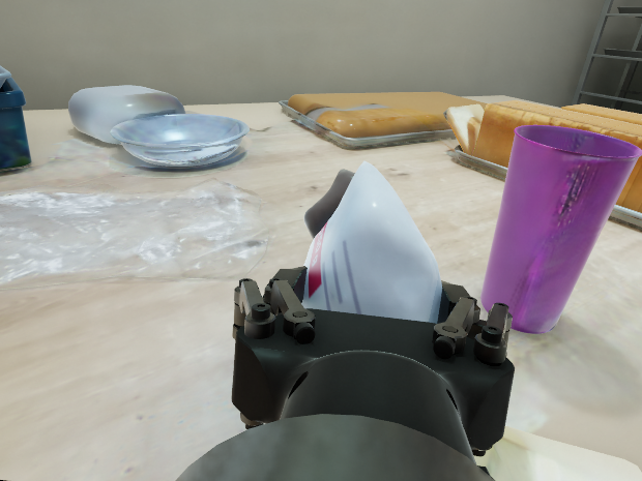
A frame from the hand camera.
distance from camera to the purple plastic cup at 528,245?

26.3 centimetres

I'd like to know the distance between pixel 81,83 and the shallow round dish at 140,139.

40.0 centimetres

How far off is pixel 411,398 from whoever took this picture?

8.2 centimetres

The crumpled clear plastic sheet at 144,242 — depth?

38.4 centimetres

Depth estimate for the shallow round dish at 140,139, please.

66.5 centimetres

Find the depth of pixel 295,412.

8.8 centimetres

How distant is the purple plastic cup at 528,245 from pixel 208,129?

62.9 centimetres

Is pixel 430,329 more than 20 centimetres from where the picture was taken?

No

